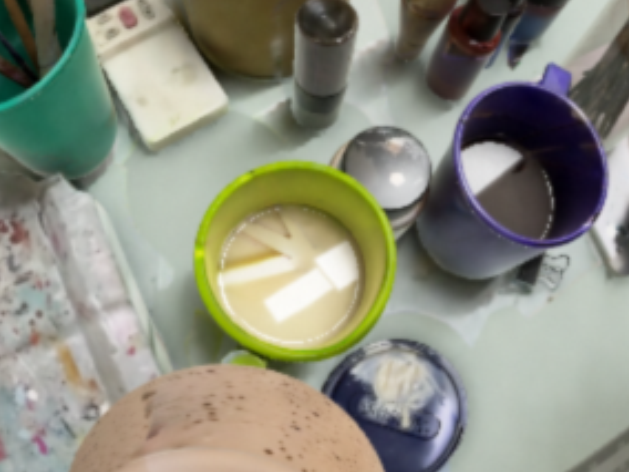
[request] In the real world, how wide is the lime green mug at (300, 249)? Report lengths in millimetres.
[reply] Somewhere near 87 mm.
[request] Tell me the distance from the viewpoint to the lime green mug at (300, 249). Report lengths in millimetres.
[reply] Around 291 mm.
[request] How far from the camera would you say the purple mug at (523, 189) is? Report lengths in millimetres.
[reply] 299 mm or so.
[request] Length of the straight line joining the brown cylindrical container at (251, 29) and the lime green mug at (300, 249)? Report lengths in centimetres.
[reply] Somewhere around 12.7 cm.
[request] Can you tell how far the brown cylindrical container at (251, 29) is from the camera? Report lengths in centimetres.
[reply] It's about 31.8 cm away.
